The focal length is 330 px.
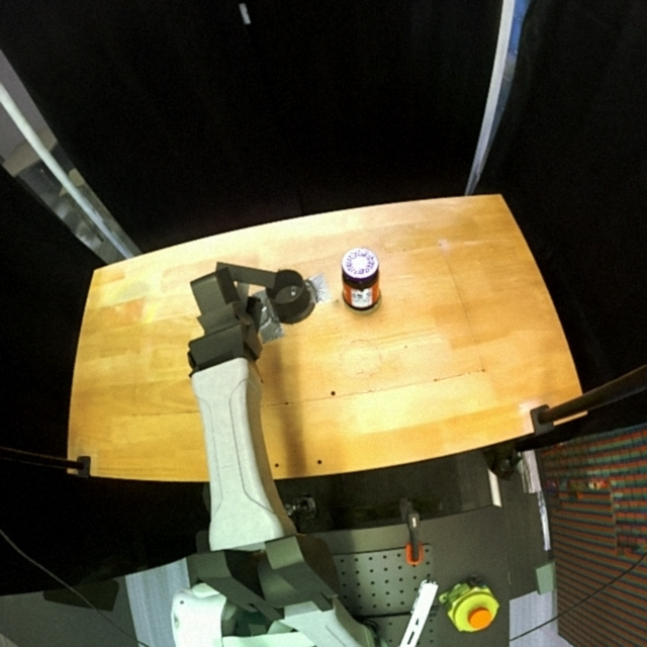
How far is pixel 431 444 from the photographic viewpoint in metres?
0.558

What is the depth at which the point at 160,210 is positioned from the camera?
1034 mm

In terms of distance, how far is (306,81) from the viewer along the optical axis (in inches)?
27.70

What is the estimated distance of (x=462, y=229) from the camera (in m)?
0.737

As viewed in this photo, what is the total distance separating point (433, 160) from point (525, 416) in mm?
819

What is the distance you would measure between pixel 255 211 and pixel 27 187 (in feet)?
4.869

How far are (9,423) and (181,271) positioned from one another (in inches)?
22.90

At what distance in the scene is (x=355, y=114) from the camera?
80.2 centimetres

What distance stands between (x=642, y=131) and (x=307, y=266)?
748 millimetres

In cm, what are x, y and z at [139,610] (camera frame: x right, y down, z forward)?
(-96.3, 149.7, 109.3)

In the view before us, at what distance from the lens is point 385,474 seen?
130.8 cm

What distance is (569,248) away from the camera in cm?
63.3

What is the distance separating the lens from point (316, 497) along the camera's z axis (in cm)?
130.0

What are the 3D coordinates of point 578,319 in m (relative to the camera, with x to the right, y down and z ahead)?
(0.640, -0.009, 0.668)

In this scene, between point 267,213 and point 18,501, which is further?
point 267,213

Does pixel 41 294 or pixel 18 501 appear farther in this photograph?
pixel 41 294

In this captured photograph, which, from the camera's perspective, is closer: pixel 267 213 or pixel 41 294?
pixel 41 294
